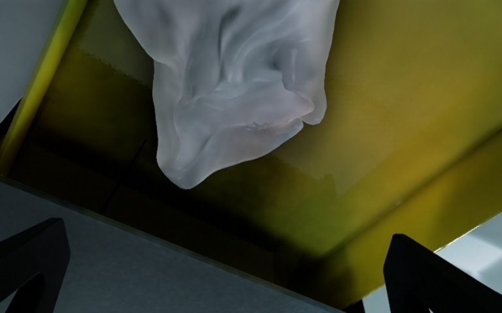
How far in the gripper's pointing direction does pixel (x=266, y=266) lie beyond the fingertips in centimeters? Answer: 11.0 cm.
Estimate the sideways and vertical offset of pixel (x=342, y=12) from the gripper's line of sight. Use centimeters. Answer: Right by 4.2 cm, then up by 4.6 cm.
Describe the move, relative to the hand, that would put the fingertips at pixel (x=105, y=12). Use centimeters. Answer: Left by 5.2 cm, then up by 4.6 cm, then forward by 8.3 cm.
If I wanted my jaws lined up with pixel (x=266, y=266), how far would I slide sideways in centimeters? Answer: Right by 1.6 cm.
